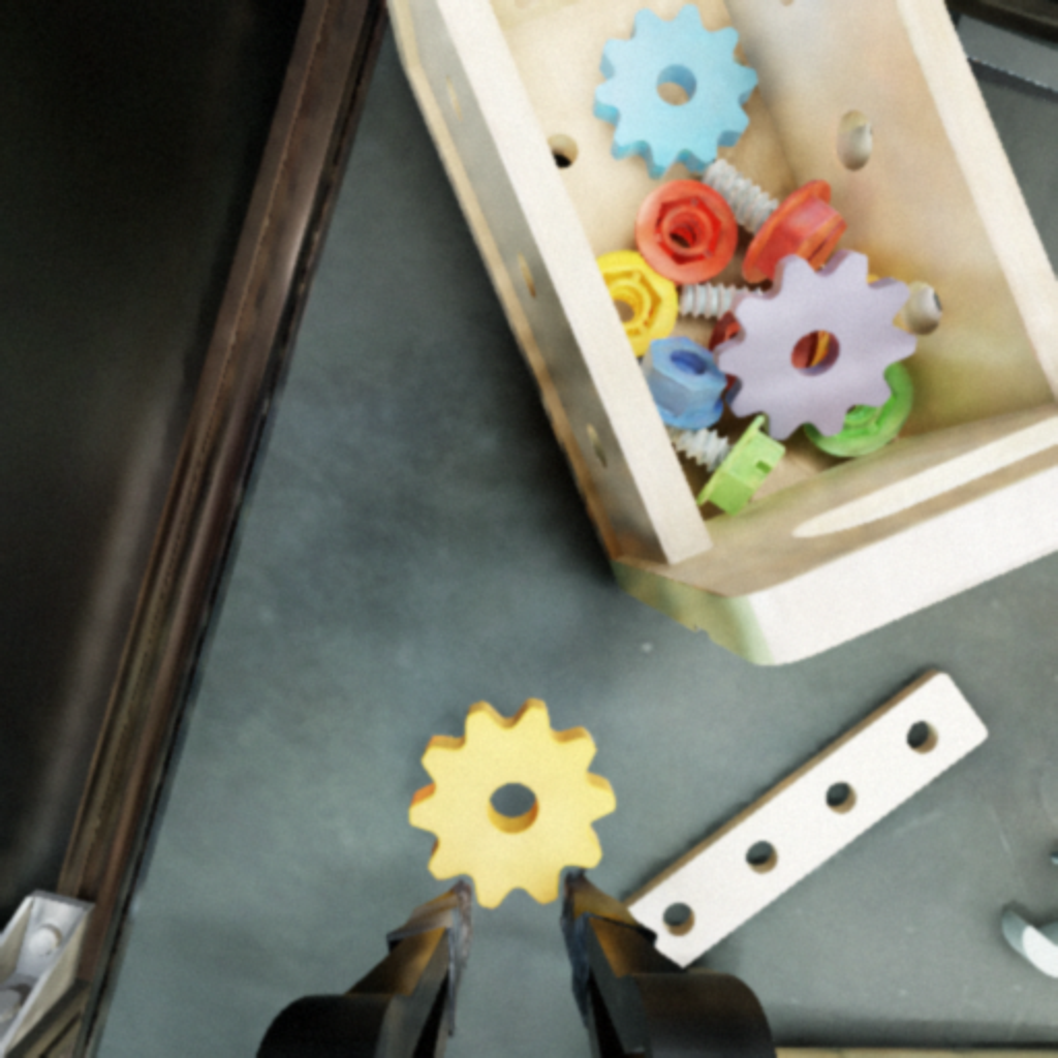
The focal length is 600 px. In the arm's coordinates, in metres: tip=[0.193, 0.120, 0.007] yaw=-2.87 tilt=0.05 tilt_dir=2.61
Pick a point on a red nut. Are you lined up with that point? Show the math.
Red nut: pixel (709, 218)
Where the gripper would land: (514, 805)
Gap right in the image: about 0.064 m
Gap up in the image: about 0.203 m
Image right, in the arm's axes = (cos(yaw), sin(yaw)) = (cos(-2.87), sin(-2.87)) = (-0.963, -0.268)
Image up, in the arm's axes = (-sin(yaw), cos(yaw)) = (0.268, -0.963)
Move = gap right * image right + gap up * image up = 0.064 * (-0.963, -0.268) + 0.203 * (0.268, -0.963) = (-0.007, -0.213) m
Target = tip + move = (0.193, 0.120) + (-0.007, -0.213) = (0.186, -0.093) m
Distance to move = sqrt((-0.007)^2 + (-0.213)^2) = 0.213 m
Lined up (within 0.02 m)? 0.213 >= 0.02, so no
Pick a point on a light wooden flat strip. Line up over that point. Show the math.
Light wooden flat strip: pixel (800, 811)
Where the gripper would land: (514, 805)
Gap right in the image: about 0.104 m
Gap up in the image: about -0.001 m
Image right, in the arm's axes = (cos(yaw), sin(yaw)) = (cos(-2.87), sin(-2.87)) = (-0.963, -0.268)
Image up, in the arm's axes = (-sin(yaw), cos(yaw)) = (0.268, -0.963)
Move = gap right * image right + gap up * image up = 0.104 * (-0.963, -0.268) + (-0.001) * (0.268, -0.963) = (-0.100, -0.027) m
Target = tip + move = (0.193, 0.120) + (-0.100, -0.027) = (0.093, 0.093) m
Distance to move = sqrt((-0.100)^2 + (-0.027)^2) = 0.104 m
Lined up already (within 0.02 m)? 0.104 >= 0.02, so no
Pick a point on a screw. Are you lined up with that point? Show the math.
Screw: pixel (695, 294)
Where the gripper would land: (514, 805)
Gap right in the image: about 0.059 m
Gap up in the image: about 0.179 m
Image right, in the arm's axes = (cos(yaw), sin(yaw)) = (cos(-2.87), sin(-2.87)) = (-0.963, -0.268)
Image up, in the arm's axes = (-sin(yaw), cos(yaw)) = (0.268, -0.963)
Move = gap right * image right + gap up * image up = 0.059 * (-0.963, -0.268) + 0.179 * (0.268, -0.963) = (-0.009, -0.188) m
Target = tip + move = (0.193, 0.120) + (-0.009, -0.188) = (0.184, -0.068) m
Distance to move = sqrt((-0.009)^2 + (-0.188)^2) = 0.188 m
Lined up (within 0.02 m)? 0.188 >= 0.02, so no
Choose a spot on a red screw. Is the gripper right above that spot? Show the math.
Red screw: pixel (813, 236)
Where the gripper would land: (514, 805)
Gap right in the image: about 0.088 m
Gap up in the image: about 0.188 m
Image right, in the arm's axes = (cos(yaw), sin(yaw)) = (cos(-2.87), sin(-2.87)) = (-0.963, -0.268)
Image up, in the arm's axes = (-sin(yaw), cos(yaw)) = (0.268, -0.963)
Move = gap right * image right + gap up * image up = 0.088 * (-0.963, -0.268) + 0.188 * (0.268, -0.963) = (-0.034, -0.205) m
Target = tip + move = (0.193, 0.120) + (-0.034, -0.205) = (0.159, -0.085) m
Distance to move = sqrt((-0.034)^2 + (-0.205)^2) = 0.208 m
Lined up (within 0.02 m)? 0.208 >= 0.02, so no
